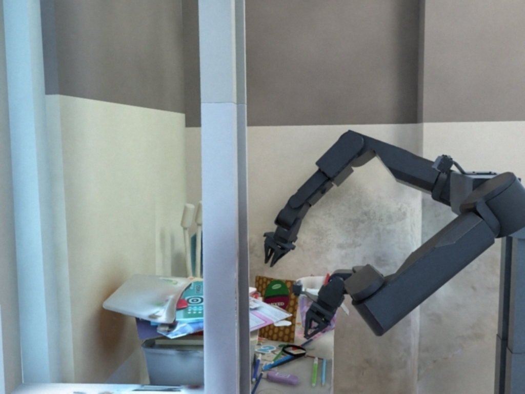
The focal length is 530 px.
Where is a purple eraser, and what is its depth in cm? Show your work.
Location: (269, 376)
Endpoints: (266, 374), (298, 381)
Apparent span = √((298 - 266)² + (381 - 374)²) = 33 px
True span ≈ 8.3 cm
Depth = focal length · true span / apparent span = 530 · 8.3 / 33 = 133.3 cm
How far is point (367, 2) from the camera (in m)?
1.809
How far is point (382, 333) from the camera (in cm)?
112.6
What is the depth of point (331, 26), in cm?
183.5
